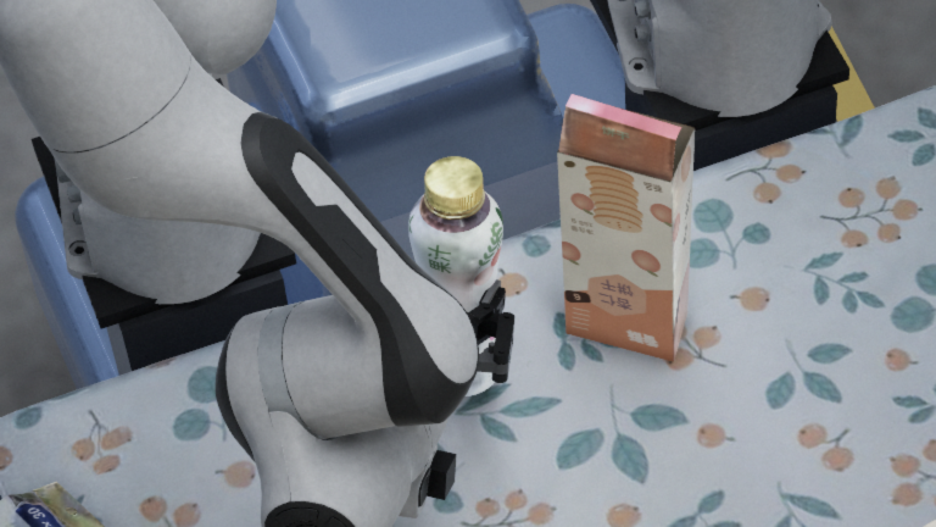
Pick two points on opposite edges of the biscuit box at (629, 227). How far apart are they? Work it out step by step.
Actual span: about 10.2 cm
Edges: (560, 225), (690, 230)
Span in the image = sqrt((690 - 560)^2 + (230 - 225)^2) = 130 px
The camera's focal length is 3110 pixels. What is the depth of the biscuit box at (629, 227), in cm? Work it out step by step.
Depth = focal length * actual span / span in the image = 3110 * 10.2 / 130 = 244.0 cm
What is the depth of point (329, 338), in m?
2.087
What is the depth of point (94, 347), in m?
3.089
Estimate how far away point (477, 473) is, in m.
2.447
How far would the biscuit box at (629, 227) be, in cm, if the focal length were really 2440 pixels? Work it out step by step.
Depth = focal length * actual span / span in the image = 2440 * 10.2 / 130 = 191.4 cm
